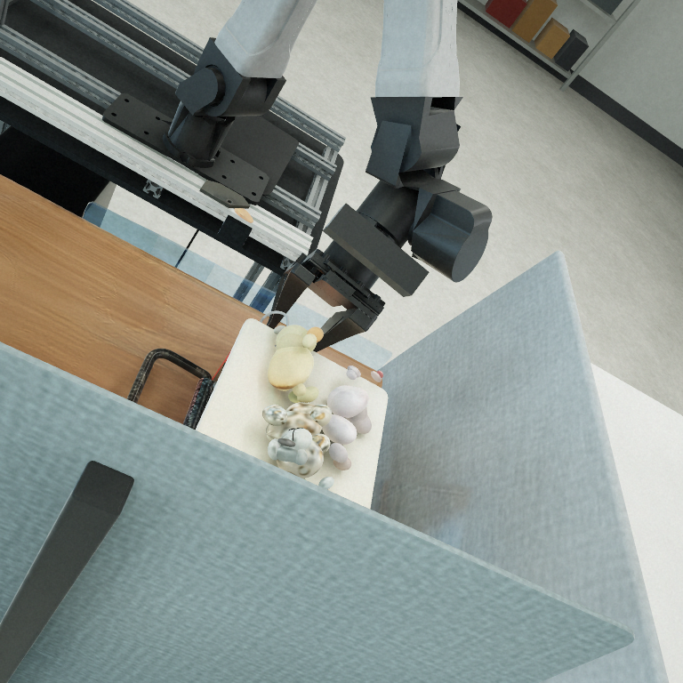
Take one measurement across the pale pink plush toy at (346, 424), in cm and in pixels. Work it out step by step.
True size ≈ 7.1 cm
Edges: (339, 469), (354, 386)
Apparent size = √((354 − 339)² + (469 − 386)²) = 84 px
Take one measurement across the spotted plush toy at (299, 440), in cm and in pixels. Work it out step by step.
True size ≈ 4.5 cm
Edges: (268, 440), (328, 440)
Apparent size = 328 − 268 = 60 px
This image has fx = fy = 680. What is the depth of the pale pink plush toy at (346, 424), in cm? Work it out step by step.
Depth = focal length × true size ÷ apparent size = 680 × 7.1 ÷ 84 = 57.5 cm
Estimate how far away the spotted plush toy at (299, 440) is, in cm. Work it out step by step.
Depth = focal length × true size ÷ apparent size = 680 × 4.5 ÷ 60 = 51.0 cm
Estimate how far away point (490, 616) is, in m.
0.33
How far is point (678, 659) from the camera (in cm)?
66.6
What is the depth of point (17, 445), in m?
0.28
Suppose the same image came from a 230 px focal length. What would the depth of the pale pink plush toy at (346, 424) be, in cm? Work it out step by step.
Depth = focal length × true size ÷ apparent size = 230 × 7.1 ÷ 84 = 19.4 cm
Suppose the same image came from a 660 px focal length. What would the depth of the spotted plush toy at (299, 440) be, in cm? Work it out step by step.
Depth = focal length × true size ÷ apparent size = 660 × 4.5 ÷ 60 = 49.5 cm
